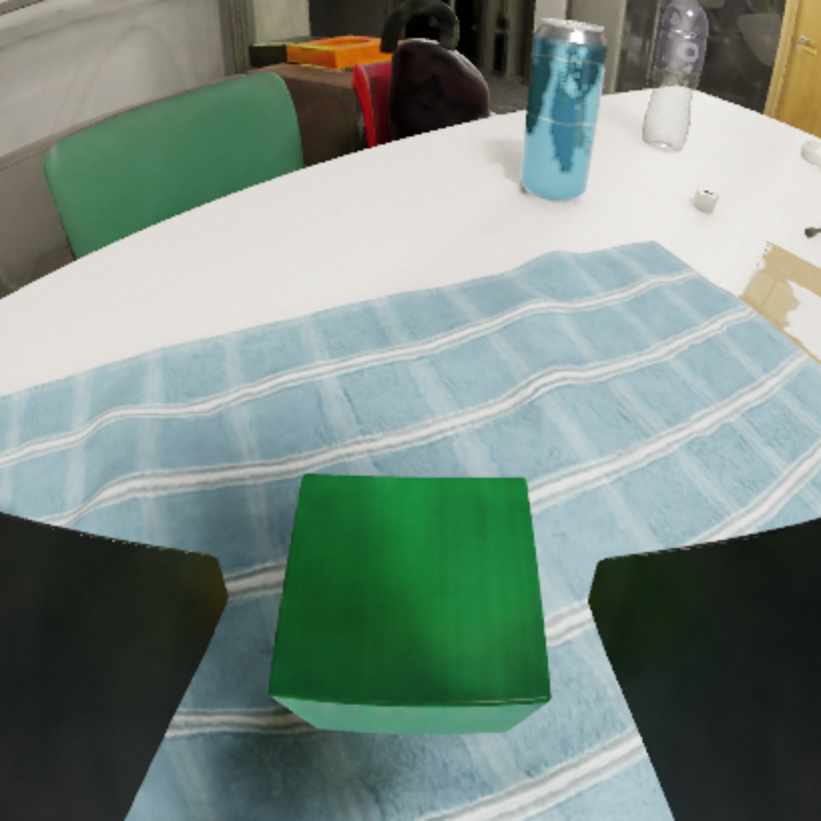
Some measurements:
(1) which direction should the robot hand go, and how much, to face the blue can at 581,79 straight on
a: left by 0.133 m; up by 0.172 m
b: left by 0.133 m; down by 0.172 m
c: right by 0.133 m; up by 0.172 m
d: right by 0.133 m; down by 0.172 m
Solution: c
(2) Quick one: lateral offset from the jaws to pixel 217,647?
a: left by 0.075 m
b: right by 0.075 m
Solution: a
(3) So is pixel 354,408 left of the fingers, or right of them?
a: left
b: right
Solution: a
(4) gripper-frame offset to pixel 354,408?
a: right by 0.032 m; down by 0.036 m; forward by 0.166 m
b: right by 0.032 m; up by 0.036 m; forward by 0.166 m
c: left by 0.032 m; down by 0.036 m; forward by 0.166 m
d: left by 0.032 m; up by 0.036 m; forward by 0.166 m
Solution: c
